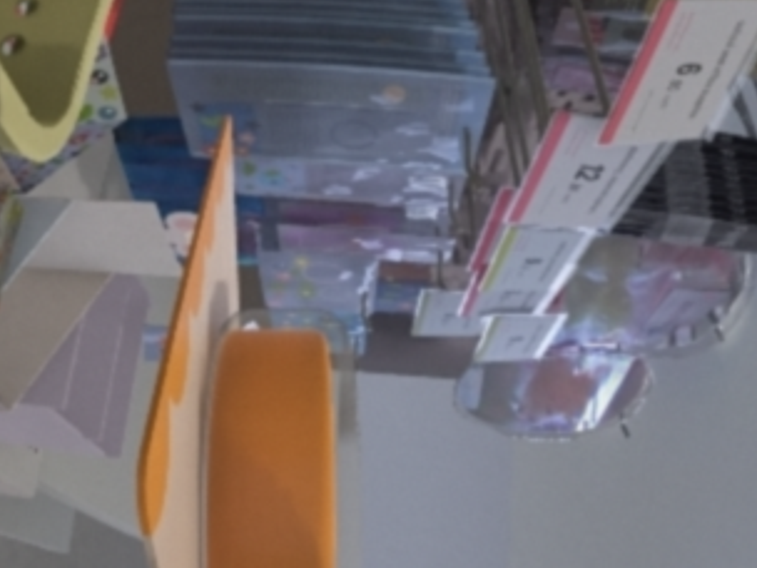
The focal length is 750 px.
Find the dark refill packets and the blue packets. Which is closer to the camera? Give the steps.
Dark refill packets: at (698, 232), depth ≈ 50.5 cm
Blue packets: at (322, 120), depth ≈ 44.3 cm
Compare the depths: 44.3 < 50.5
Closer: blue packets
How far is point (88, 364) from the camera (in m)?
0.605
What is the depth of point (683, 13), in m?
0.211
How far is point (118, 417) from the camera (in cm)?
65.5
